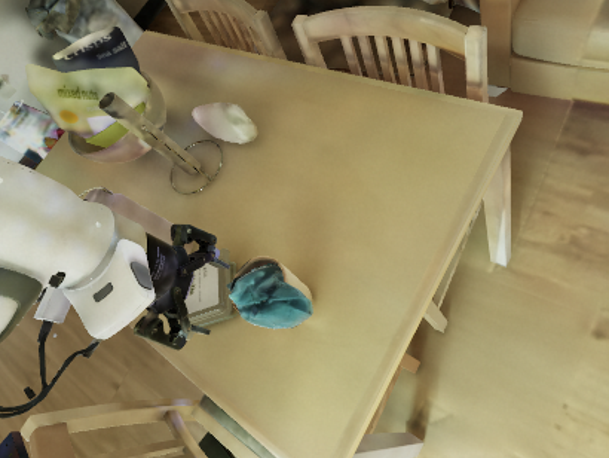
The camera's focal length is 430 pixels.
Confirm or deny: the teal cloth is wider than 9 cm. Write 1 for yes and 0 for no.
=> 1
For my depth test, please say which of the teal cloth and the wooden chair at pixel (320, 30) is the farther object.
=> The wooden chair.
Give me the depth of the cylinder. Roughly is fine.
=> 92 cm.
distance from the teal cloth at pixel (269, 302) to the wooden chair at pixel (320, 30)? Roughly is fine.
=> 68 cm.
